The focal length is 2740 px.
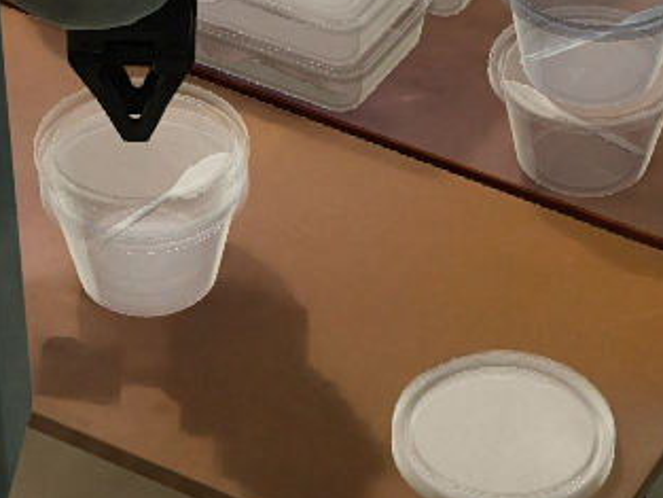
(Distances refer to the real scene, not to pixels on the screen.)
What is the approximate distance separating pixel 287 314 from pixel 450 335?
0.308 feet

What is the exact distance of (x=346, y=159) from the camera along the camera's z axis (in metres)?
1.669

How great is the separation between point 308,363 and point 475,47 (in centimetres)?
31.6

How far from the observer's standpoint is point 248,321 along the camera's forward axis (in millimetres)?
1555

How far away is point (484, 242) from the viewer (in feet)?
5.282

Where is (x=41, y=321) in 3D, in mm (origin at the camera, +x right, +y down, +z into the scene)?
(-165, 41, 1554)

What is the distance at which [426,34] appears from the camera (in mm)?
1767

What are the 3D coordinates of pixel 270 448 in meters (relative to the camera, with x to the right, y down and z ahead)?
(-0.033, 0.107, 1.477)

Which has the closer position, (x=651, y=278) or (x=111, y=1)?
(x=111, y=1)

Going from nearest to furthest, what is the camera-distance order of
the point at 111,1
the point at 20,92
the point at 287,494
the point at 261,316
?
the point at 111,1, the point at 287,494, the point at 261,316, the point at 20,92

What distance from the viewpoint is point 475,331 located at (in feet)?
5.085

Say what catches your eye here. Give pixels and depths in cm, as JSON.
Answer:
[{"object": "clear plastic bowl", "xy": [183, 217], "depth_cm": 148.9}]

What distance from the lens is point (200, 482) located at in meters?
1.457

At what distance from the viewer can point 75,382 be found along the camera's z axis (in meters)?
1.515

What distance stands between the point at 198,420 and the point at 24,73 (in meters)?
0.340

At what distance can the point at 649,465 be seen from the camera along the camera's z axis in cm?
146.9

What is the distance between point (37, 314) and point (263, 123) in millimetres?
219

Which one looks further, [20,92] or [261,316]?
[20,92]
